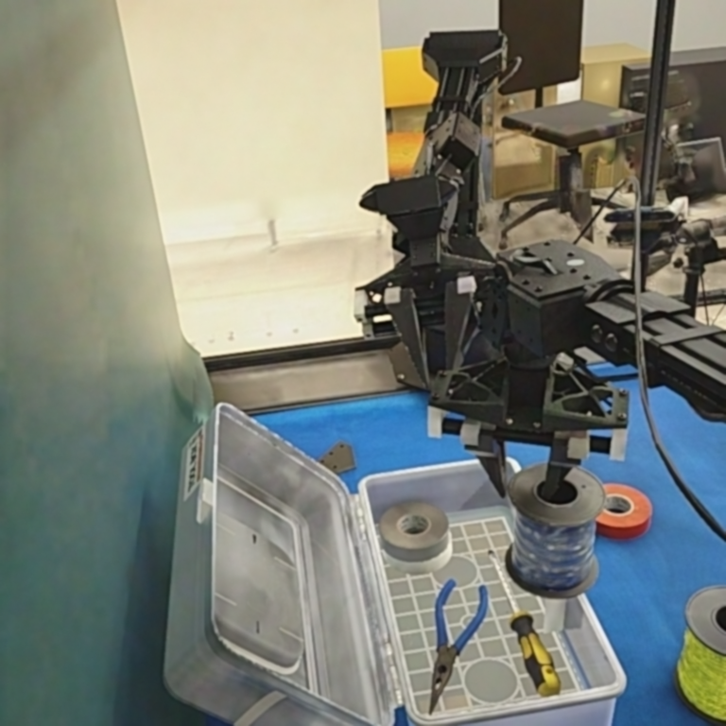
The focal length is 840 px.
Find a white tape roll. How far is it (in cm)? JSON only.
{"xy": [419, 569], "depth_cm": 87.0}
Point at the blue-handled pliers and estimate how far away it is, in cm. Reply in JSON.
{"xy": [447, 660], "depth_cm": 76.5}
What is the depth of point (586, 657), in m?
0.74
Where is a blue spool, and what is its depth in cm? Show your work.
Position in the image: (554, 545)
Opposite edges: (514, 529), (594, 532)
Apparent span = √((594 - 514)² + (532 - 529)²) = 80 px
Real span ≈ 6.6 cm
Distance from the camera = focal length · real span / apparent span = 840 · 6.6 / 80 = 69.3 cm
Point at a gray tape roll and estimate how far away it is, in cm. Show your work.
Position in the image: (427, 513)
Opposite edges: (379, 532), (449, 532)
Apparent span = 449 - 379 = 70 px
Real span ≈ 7.3 cm
Distance from the camera = focal length · real span / apparent span = 840 · 7.3 / 70 = 87.6 cm
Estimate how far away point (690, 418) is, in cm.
109.5
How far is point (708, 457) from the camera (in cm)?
102.2
